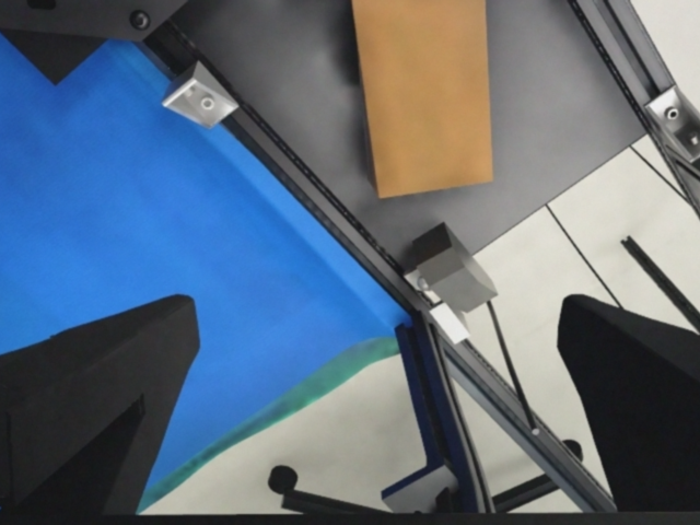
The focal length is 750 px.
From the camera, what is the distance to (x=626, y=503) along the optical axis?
0.361 ft

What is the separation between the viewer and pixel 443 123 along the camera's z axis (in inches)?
14.84

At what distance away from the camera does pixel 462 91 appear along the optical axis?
370mm

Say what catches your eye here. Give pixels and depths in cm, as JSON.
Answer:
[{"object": "brown block", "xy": [401, 53], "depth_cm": 35.8}]

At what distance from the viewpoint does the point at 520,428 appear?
504 mm

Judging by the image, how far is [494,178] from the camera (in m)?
0.43

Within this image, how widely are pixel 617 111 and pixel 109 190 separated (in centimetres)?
28.2

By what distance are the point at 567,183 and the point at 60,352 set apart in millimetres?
374

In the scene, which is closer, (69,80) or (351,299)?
(69,80)

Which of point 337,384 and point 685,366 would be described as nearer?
point 685,366

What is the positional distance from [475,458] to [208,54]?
237 millimetres

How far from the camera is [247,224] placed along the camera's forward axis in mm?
420

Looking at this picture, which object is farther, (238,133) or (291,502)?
(291,502)

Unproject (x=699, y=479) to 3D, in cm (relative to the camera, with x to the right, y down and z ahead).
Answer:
(5.0, 3.1, 10.6)

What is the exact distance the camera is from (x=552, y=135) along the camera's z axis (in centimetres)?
41.6

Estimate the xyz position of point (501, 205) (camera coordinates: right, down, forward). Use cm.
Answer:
(8.9, -3.4, 43.5)

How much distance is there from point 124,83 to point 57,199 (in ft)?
0.26

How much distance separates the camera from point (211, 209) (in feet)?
1.36
